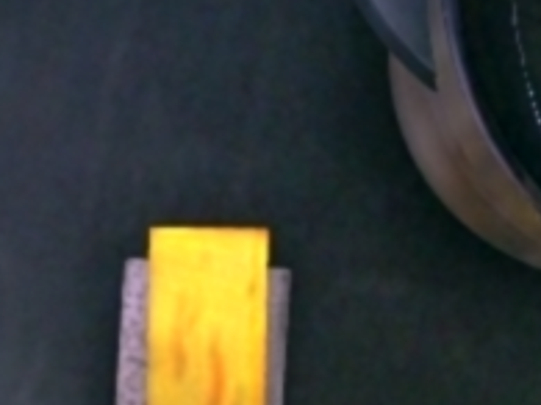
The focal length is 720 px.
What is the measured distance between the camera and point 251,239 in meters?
0.152

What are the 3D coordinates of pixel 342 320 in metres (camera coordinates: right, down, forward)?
(0.018, 0.030, 0.183)

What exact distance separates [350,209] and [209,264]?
50mm

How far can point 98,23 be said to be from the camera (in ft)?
0.595

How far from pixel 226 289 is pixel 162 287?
1.3 centimetres

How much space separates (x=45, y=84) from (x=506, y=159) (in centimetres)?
11.0

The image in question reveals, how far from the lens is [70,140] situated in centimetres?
17.8

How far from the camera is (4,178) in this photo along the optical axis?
174 millimetres

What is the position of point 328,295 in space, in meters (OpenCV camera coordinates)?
(0.014, 0.024, 0.183)

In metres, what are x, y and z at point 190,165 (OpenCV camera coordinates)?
(-0.021, -0.009, 0.181)

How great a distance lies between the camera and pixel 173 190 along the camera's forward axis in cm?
18.0

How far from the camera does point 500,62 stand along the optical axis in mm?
126

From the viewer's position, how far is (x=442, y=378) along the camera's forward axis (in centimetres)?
18.5

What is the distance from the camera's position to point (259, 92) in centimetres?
18.5

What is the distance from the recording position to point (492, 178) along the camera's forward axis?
138 mm
